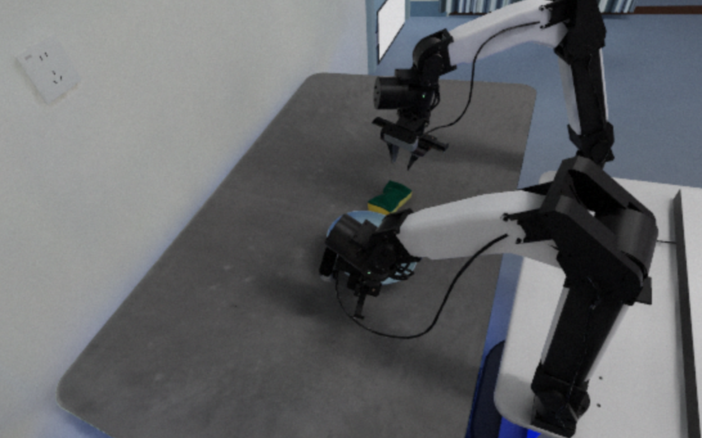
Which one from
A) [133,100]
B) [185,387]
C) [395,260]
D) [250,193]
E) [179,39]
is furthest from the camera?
[250,193]

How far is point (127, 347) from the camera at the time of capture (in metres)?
0.820

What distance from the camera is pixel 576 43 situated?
0.798 metres

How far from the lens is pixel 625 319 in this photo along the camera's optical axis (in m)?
0.818

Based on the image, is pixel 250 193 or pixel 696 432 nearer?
pixel 696 432

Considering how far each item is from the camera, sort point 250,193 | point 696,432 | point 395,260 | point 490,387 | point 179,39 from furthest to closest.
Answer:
point 490,387 → point 250,193 → point 179,39 → point 696,432 → point 395,260

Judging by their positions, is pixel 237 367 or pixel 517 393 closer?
pixel 517 393

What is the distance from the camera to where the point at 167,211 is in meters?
1.010

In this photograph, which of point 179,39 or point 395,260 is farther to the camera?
point 179,39

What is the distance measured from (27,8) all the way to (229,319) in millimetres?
653

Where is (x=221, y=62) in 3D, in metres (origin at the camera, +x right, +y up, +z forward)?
(-0.354, 0.418, 1.116)

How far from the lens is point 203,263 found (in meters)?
0.978

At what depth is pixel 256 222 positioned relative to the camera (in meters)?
1.068

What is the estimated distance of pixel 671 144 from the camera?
234.6cm

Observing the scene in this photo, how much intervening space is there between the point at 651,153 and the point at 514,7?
1.931m

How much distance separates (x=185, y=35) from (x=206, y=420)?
2.803ft

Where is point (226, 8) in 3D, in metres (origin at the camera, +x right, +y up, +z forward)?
(-0.332, 0.548, 1.099)

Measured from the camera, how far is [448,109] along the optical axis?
1.367 metres

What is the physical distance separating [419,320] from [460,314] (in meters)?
0.081

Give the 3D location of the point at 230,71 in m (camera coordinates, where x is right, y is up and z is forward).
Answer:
(-0.343, 0.409, 1.160)

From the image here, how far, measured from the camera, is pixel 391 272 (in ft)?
2.105

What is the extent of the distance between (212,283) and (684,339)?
90.0cm

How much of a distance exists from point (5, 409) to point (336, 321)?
25.75 inches
